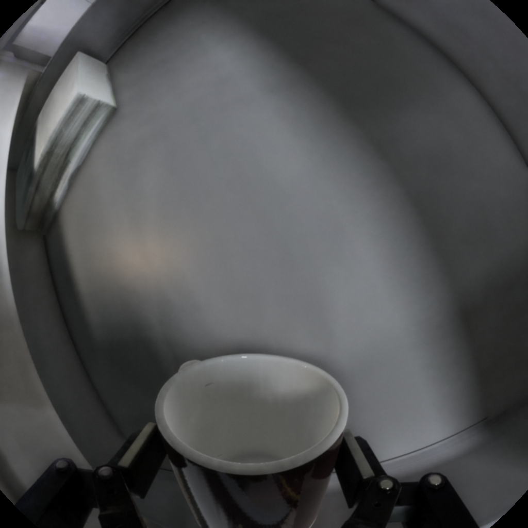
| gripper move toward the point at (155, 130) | 7.4 centimetres left, 19.1 centimetres up and 3.9 centimetres forward |
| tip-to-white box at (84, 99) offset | 15.3 centimetres left, 23.8 centimetres up and 2.4 centimetres forward |
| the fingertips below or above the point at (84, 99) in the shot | Below |
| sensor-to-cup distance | 13.0 centimetres |
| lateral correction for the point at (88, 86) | Left |
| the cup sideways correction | 0.3 centimetres left |
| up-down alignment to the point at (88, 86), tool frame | 25.7 centimetres up |
